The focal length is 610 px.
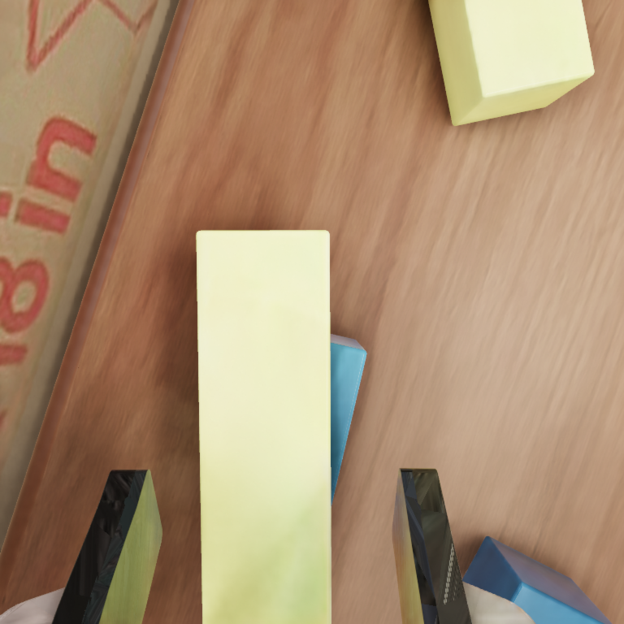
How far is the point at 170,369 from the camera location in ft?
0.586

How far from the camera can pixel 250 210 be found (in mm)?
177

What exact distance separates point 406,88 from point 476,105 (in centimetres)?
2.8

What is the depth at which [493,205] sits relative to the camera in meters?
0.178

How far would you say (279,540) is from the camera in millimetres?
137

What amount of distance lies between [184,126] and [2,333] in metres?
0.081

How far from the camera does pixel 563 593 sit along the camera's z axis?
16.3 centimetres

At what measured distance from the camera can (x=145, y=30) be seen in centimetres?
19.5

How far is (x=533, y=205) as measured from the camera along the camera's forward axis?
0.179 metres

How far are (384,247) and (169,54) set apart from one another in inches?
3.30

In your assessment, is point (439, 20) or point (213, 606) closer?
point (213, 606)

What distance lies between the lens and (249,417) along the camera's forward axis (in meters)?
0.135

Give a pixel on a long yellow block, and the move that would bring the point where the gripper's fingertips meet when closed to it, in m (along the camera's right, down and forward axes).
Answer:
[270,428], offset (-0.002, -0.011, 0.009)

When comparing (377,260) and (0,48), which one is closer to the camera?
(0,48)

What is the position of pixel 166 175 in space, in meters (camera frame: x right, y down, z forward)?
(-0.042, -0.039, 0.176)

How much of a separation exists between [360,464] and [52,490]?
91 mm

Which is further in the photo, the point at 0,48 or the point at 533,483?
the point at 533,483

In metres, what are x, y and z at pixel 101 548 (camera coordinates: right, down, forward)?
(-0.035, 0.040, 0.102)
